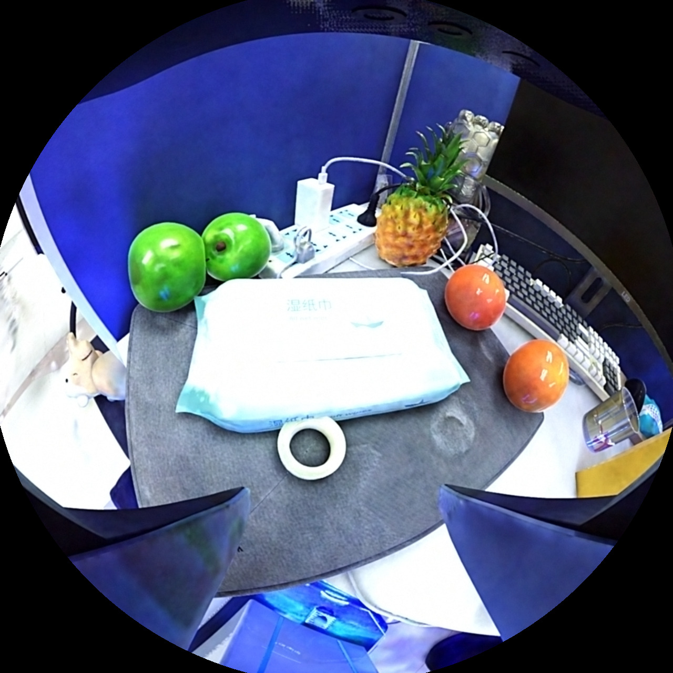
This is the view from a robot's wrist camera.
Input: Compare the light blue wipes pack @ (366, 365) with the pineapple @ (406, 222): which one is closer to the camera? Tell me briefly.
Output: The light blue wipes pack sits closer.
Input: please estimate depth for the orange red fruit @ (530, 382)
Tell me briefly.
Output: Close to 167 mm.
Input: For this image, determine the depth of the clear cup @ (593, 416). Tell me briefly.
Output: It's about 201 mm away.
Input: Please give distance of the point at (191, 152) from the orange red fruit @ (530, 382). Tell me briefly.
Output: Straight line: 392 mm.
Input: What's the depth of the tape roll @ (335, 440) in this frame? Tell me briefly.
Output: Roughly 149 mm.
Input: How far into the scene is the green apple @ (156, 277), counting from the camera? Tell me briefly.
Output: Roughly 144 mm.
Input: The point at (528, 472) or the point at (241, 416): which one is farther away from the camera? Tell me briefly.
Output: The point at (528, 472) is the farther one.
Input: How far does the light blue wipes pack @ (366, 365) sit from the tape roll @ (335, 440)? Tell me briefly.
Output: Straight line: 57 mm.
